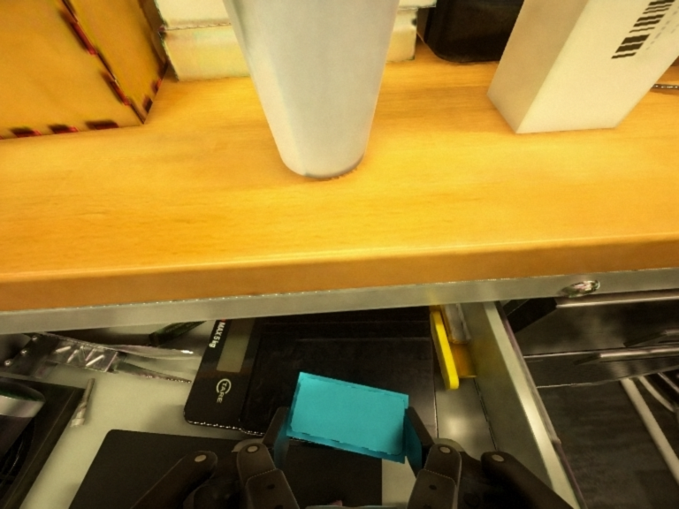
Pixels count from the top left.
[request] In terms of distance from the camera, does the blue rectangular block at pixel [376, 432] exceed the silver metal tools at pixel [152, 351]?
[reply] no
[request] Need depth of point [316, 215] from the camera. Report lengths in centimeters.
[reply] Around 15.2 centimeters.
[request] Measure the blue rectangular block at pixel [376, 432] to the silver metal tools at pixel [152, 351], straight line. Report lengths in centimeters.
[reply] The distance is about 19.8 centimeters.
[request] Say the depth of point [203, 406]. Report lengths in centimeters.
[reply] I'd estimate 21.4 centimeters.
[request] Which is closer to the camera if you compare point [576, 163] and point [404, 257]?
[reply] Point [404, 257] is nearer.
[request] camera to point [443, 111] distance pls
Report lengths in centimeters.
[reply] Roughly 20.8 centimeters from the viewpoint.
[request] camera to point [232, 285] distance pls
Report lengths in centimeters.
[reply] Roughly 15.4 centimeters from the viewpoint.
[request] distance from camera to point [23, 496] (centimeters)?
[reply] It's 20.1 centimeters away.
